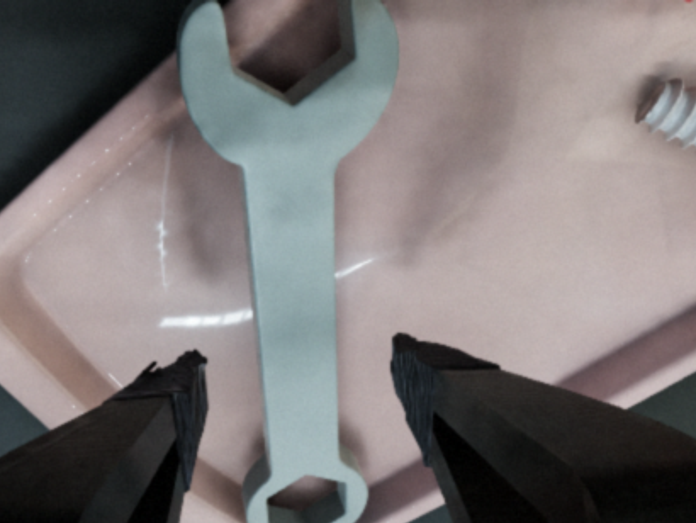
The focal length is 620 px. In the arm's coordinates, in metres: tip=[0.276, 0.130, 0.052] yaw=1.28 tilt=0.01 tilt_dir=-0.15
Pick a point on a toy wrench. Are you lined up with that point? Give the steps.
Toy wrench: pixel (292, 233)
Where the gripper would land: (297, 339)
Error right in the picture ≈ -0.001 m
Error up in the picture ≈ 0.030 m
Picture right, in the arm's axes = (cos(yaw), sin(yaw)) = (cos(1.28), sin(1.28)) = (0.287, 0.958)
Picture up, in the arm's axes = (-sin(yaw), cos(yaw)) = (-0.958, 0.287)
Move = error right × picture right + error up × picture up = -0.001 × (0.287, 0.958) + 0.030 × (-0.958, 0.287) = (-0.029, 0.008) m
Goal = tip + move = (0.276, 0.130) + (-0.029, 0.008) = (0.247, 0.138) m
Distance to move = √((-0.029)² + 0.008²) = 0.030 m
Lined up (within 0.02 m)? 0.030 ≥ 0.02, so no
